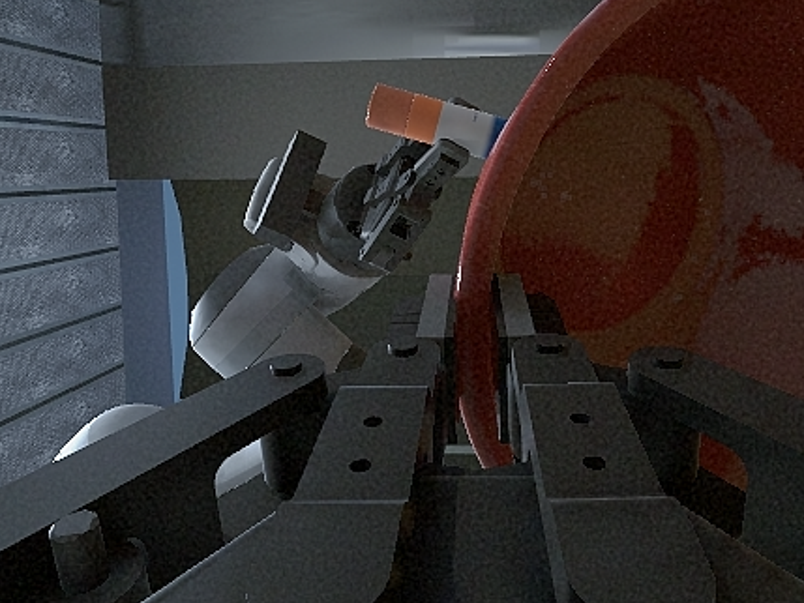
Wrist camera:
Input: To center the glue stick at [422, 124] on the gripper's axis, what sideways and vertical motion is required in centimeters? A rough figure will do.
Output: I'd say 3 cm to the left and 1 cm up.
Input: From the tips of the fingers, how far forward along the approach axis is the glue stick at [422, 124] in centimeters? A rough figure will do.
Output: Close to 27 cm.
